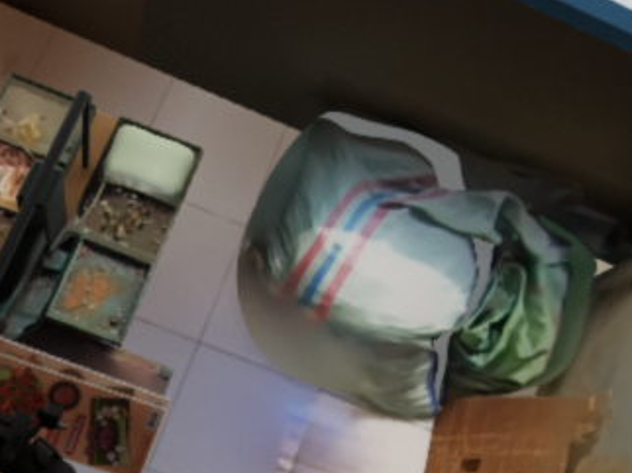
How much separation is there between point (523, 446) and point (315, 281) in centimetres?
56.2

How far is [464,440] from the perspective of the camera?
2.31 meters

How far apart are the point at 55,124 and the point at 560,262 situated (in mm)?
1167

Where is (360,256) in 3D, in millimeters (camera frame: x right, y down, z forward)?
(97, 42, 2216)

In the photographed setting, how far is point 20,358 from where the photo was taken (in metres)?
1.58

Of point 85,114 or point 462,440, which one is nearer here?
point 85,114

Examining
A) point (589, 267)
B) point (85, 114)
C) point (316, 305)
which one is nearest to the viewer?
point (85, 114)

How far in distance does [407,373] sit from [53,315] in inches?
38.02

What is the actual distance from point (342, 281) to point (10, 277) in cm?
88.0

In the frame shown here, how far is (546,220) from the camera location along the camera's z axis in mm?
2370

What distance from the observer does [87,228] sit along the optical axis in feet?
5.58

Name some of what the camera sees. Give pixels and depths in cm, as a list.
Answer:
- dark green metal press (24,305): 163.1 cm
- white striped woven sack (366,315): 219.4 cm

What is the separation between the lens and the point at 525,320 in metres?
2.26

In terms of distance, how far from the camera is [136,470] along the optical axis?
1.62 metres

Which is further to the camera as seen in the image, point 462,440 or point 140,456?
point 462,440

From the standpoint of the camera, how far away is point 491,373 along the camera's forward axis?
2.31 m

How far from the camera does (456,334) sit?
2325 mm

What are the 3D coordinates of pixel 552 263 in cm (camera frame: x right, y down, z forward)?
(53.2, 6.2, 228.9)
